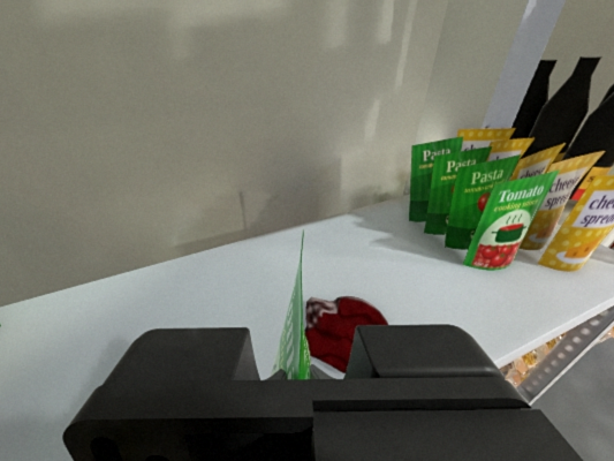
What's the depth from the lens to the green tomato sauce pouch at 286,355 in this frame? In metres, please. 0.125 m
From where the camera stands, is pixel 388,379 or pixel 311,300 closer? pixel 388,379
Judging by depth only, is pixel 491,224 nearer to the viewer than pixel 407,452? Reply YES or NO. NO
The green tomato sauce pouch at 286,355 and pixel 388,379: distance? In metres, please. 0.098 m
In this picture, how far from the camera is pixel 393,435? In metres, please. 0.032 m
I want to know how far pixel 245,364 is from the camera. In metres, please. 0.045 m
